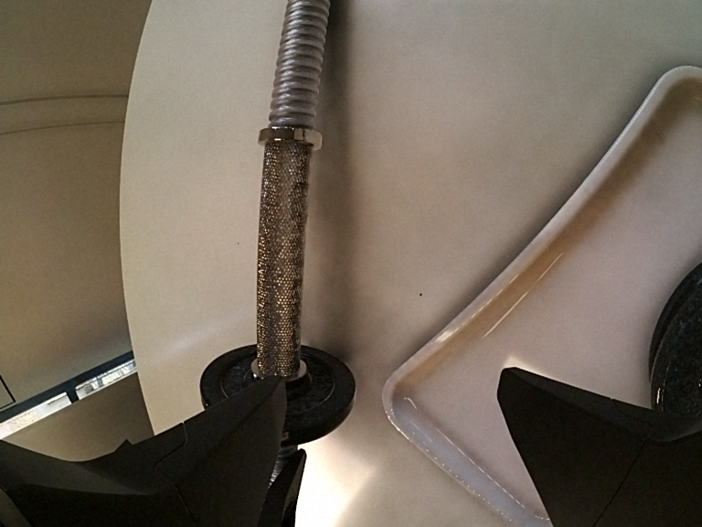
Of the spot at pixel 659,182 and the silver dumbbell bar at 275,336, the one farther from the camera is the silver dumbbell bar at 275,336.
From where the picture was taken, the spot at pixel 613,409 is about 43 millimetres away.
The spot at pixel 676,184 is at a depth of 82 millimetres.
Looking at the spot at pixel 193,300 and the spot at pixel 473,414, the one further back is the spot at pixel 193,300.
Seen from the camera, the spot at pixel 670,386 lies at a depth of 77 millimetres.
The camera is separated from the spot at pixel 128,240 by 373 millimetres.
